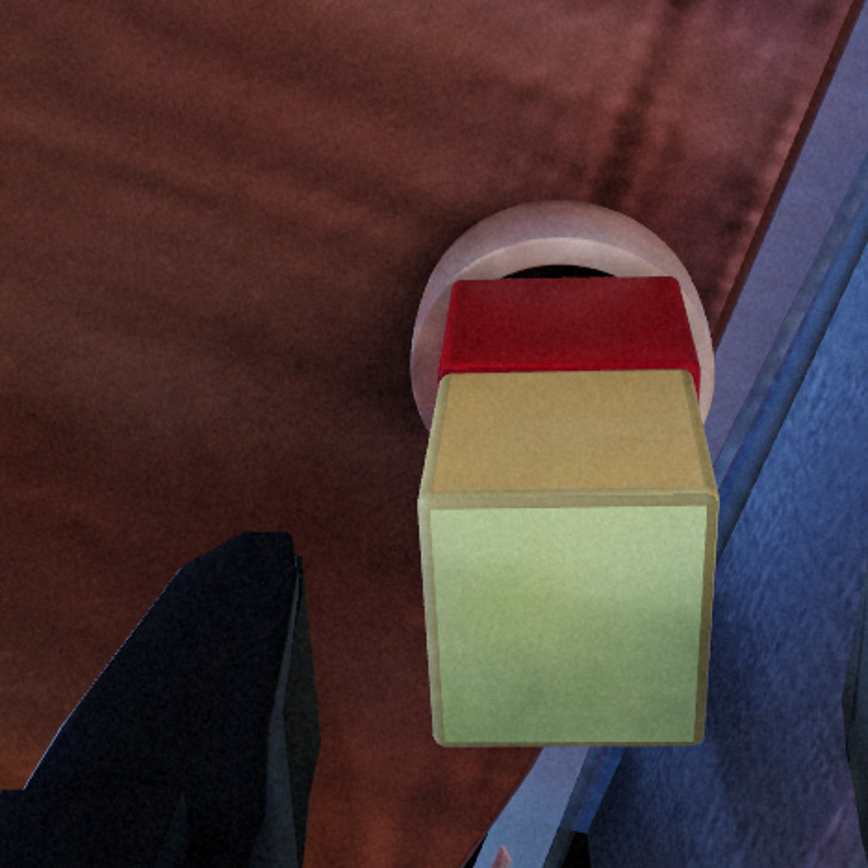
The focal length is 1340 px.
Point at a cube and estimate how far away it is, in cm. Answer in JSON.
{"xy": [542, 481], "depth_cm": 13.0}
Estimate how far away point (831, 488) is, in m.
0.450
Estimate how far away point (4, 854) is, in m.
0.087
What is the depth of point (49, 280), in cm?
19.7
